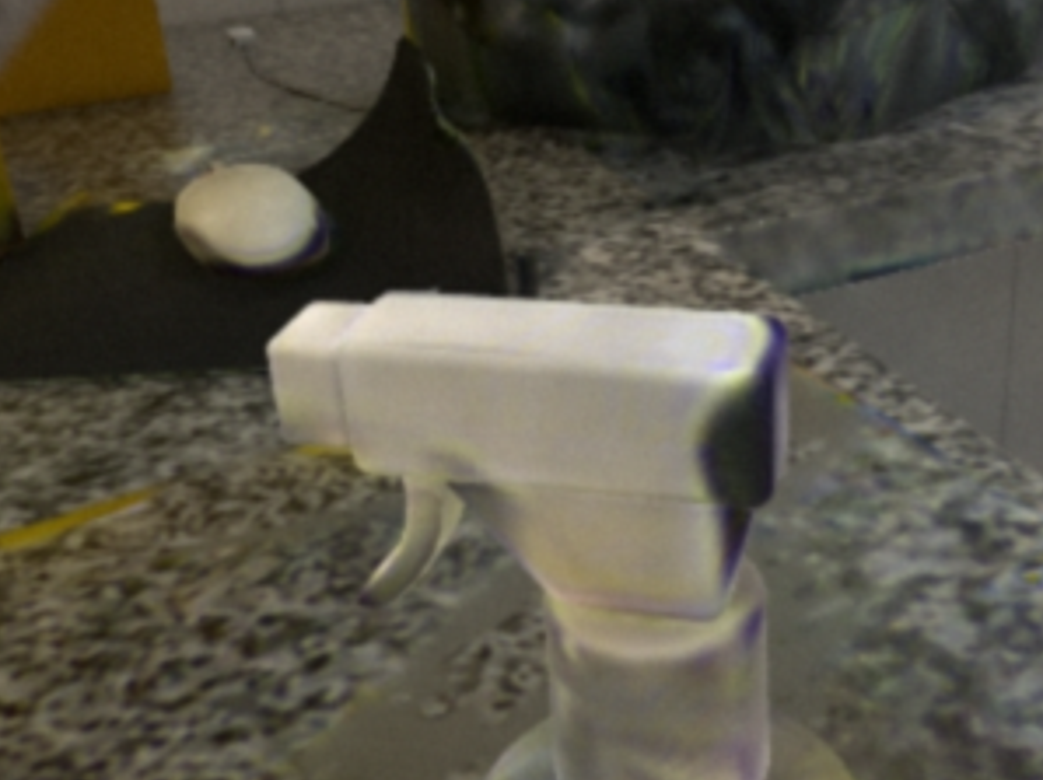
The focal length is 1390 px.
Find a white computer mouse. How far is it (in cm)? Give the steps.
Pixel: (264, 201)
Opposite edges: (207, 268), (297, 178)
Apparent span = sqrt((297 - 207)^2 + (268 - 178)^2) = 127 px
True span ≈ 5.0 cm
Depth = focal length * true span / apparent span = 1390 * 5.0 / 127 = 54.7 cm
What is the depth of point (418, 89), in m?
0.564
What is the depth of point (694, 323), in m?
0.173
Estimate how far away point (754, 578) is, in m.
0.190
